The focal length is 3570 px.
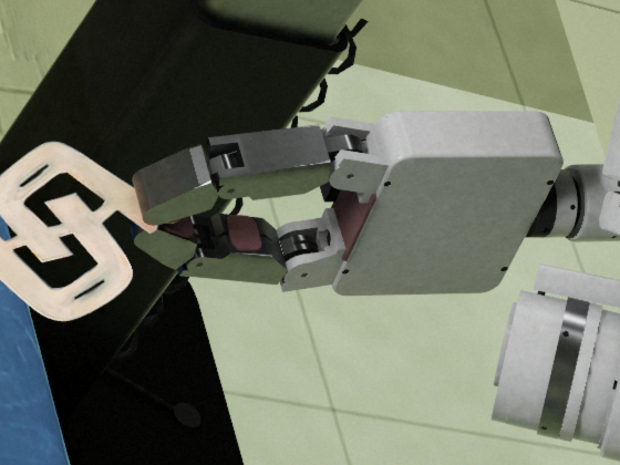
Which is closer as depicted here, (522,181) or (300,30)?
(522,181)

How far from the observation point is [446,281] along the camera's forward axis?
2474 mm

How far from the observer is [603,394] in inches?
86.03

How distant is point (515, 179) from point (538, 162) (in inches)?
0.85

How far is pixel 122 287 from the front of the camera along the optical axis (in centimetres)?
230.6

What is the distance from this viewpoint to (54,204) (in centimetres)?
233.5

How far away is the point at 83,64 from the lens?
114.33 inches

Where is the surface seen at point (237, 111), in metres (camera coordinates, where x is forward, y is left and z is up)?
(2.847, 0.058, 0.097)

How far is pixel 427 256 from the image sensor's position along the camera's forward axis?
2.443 m

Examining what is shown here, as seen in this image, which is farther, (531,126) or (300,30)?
(300,30)

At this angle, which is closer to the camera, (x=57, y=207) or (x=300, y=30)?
(x=57, y=207)

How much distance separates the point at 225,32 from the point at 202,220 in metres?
0.391

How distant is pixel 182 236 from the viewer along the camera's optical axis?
7.759 ft

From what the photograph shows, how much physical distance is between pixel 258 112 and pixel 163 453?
46.4cm

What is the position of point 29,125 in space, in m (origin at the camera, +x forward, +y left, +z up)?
(2.971, 0.234, 0.089)

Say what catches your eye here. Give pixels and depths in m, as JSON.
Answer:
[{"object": "pale interlocked cutout", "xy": [30, 282], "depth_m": 2.289}]

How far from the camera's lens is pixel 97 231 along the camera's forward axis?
2330 mm

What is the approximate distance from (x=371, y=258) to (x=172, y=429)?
0.831 meters
